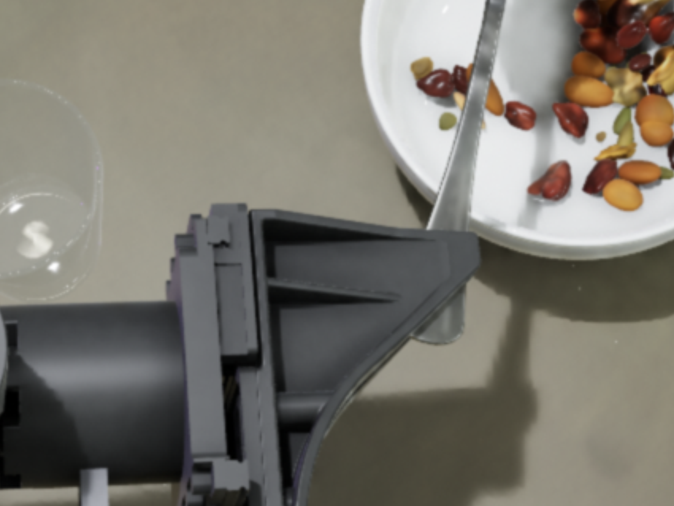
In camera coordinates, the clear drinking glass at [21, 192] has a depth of 77.9 cm.
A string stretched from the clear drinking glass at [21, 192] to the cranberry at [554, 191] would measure 20.9 cm.
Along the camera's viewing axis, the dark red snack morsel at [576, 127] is 77.6 cm out.
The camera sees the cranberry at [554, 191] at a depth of 76.1 cm.
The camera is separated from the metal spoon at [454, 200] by 65.2 cm.
